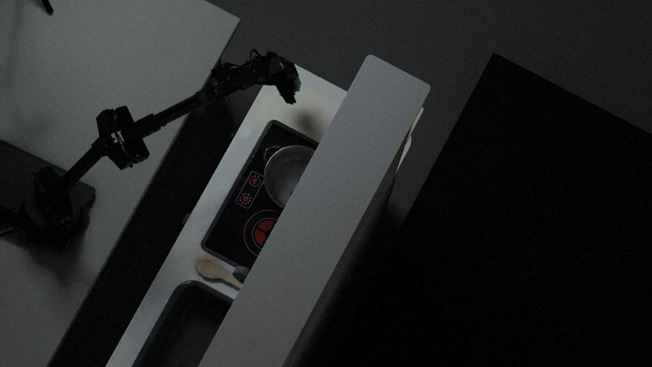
Estimate depth: the surface at 171,341. Answer in m.
4.39 m.
Of the wooden spoon at 210,264 and the surface at 391,39, which lies nearer to the camera?
The wooden spoon at 210,264.
Guess how far the surface at 62,75 is from the lens. Answer in m.
4.55 m.
Work out how far the surface at 575,316 is from the wooden spoon at 210,264. Answer in m.
0.93 m.
I'd like to know which is nearer the camera: the surface at 309,334 or the surface at 239,105.
The surface at 309,334.
